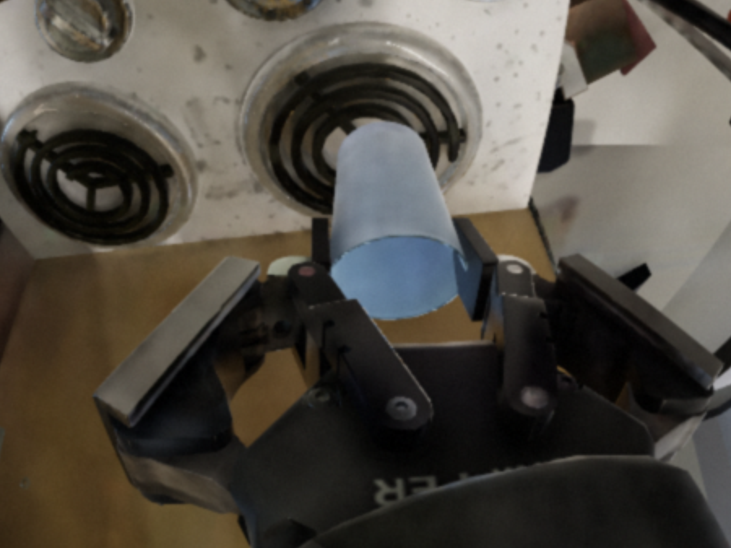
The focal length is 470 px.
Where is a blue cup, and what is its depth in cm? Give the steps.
Position in the image: (393, 244)
Edges: (350, 133), (416, 316)
Apparent span = sqrt((416 - 350)^2 + (316 - 133)^2) = 195 px
True span: about 7.6 cm
Distance from the camera = focal length * true span / apparent span = 470 * 7.6 / 195 = 18.3 cm
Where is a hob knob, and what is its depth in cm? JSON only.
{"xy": [83, 12], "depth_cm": 17.9}
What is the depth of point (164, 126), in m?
0.239
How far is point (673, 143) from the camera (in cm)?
91.7
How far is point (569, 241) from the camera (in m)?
1.217
